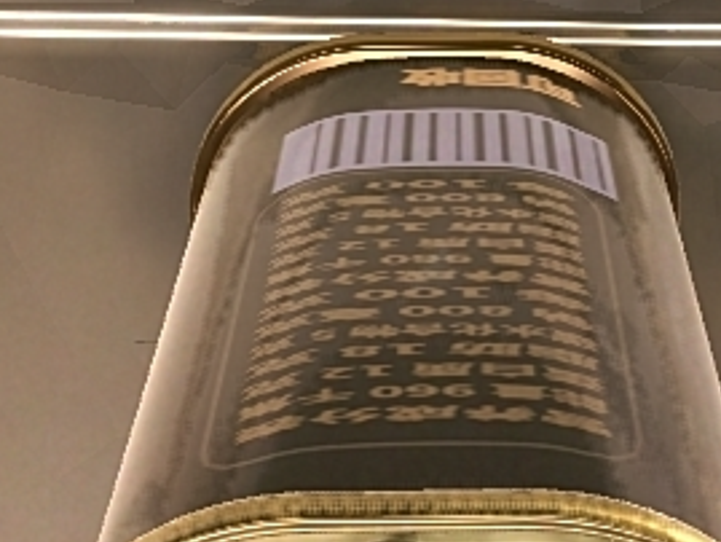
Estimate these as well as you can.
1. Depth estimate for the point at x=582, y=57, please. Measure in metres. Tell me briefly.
That's 0.18 m.
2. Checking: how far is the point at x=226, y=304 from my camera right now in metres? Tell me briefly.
Roughly 0.14 m.
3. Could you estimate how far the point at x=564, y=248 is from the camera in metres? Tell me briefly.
0.14 m.
